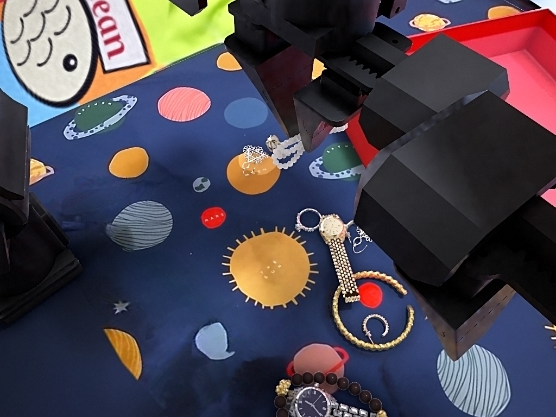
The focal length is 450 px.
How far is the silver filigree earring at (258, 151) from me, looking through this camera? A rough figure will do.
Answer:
16 inches
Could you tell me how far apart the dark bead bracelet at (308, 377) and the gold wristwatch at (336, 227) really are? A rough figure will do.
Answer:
5 inches
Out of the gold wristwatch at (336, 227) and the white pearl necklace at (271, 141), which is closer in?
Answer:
The white pearl necklace
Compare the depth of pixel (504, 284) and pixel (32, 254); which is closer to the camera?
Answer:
Pixel (504, 284)
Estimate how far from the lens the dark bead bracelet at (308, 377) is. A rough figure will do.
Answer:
12 inches
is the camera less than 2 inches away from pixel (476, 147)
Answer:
No
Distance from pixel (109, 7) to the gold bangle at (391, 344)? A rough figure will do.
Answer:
17 inches
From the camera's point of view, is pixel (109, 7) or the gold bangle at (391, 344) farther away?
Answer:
Pixel (109, 7)
